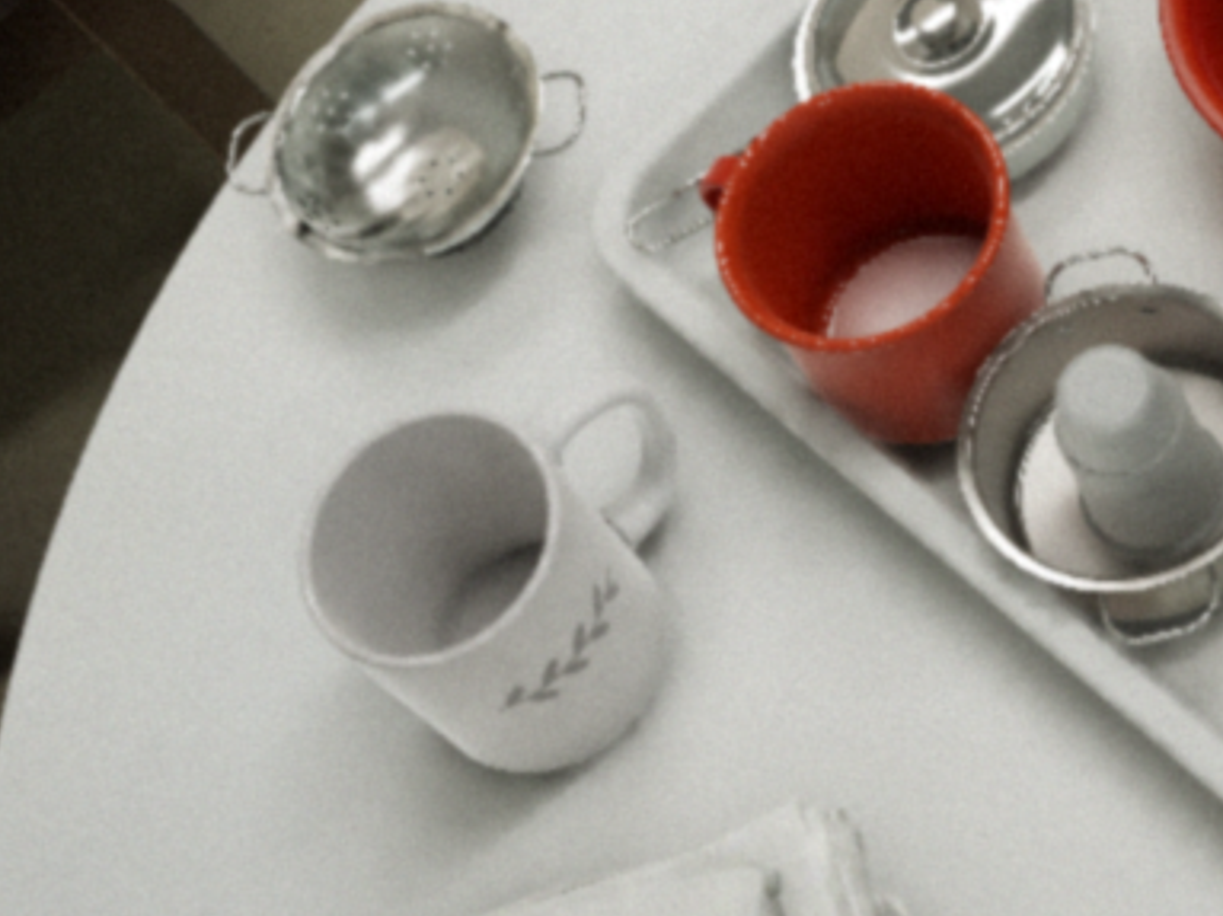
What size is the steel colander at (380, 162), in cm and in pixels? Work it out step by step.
Real size ≈ 10.0 cm
Opposite edges: (308, 245), (504, 22)
Apparent size = √((504 - 308)² + (245 - 22)²) = 297 px
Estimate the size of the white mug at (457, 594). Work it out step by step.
Real size ≈ 10.1 cm
Opposite edges: (316, 624), (634, 558)
Apparent size = √((634 - 316)² + (624 - 558)²) = 325 px
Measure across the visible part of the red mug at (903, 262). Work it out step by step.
Real size ≈ 9.6 cm
Opposite edges: (773, 121), (989, 354)
Apparent size = √((989 - 773)² + (354 - 121)²) = 318 px
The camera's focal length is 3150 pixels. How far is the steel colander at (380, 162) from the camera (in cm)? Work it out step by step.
Distance = focal length × real size / apparent size = 3150 × 10.0 / 297 = 106.1 cm
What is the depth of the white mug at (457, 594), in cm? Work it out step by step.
Distance = focal length × real size / apparent size = 3150 × 10.1 / 325 = 97.9 cm
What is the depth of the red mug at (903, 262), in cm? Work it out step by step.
Distance = focal length × real size / apparent size = 3150 × 9.6 / 318 = 95.1 cm
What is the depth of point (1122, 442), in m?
0.878
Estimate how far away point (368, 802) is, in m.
0.980
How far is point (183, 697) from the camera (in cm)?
102.0
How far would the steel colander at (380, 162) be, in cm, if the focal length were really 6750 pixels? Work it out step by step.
Distance = focal length × real size / apparent size = 6750 × 10.0 / 297 = 227.3 cm
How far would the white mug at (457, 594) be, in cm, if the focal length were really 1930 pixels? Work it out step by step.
Distance = focal length × real size / apparent size = 1930 × 10.1 / 325 = 60.0 cm
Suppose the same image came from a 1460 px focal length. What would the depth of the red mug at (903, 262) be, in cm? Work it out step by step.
Distance = focal length × real size / apparent size = 1460 × 9.6 / 318 = 44.1 cm
